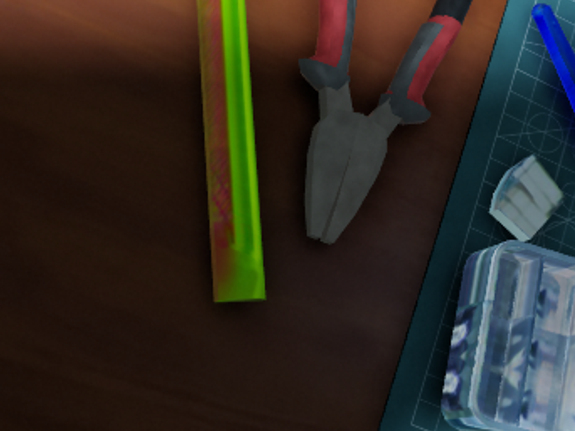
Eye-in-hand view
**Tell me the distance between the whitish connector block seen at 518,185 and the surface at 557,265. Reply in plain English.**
I'd say 35 mm.

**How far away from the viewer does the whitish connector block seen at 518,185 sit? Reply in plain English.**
Approximately 526 mm.

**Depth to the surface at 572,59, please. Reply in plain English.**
The surface at 572,59 sits about 540 mm away.

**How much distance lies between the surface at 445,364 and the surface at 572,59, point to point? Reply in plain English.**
approx 134 mm

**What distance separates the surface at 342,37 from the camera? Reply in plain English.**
Somewhere near 507 mm.

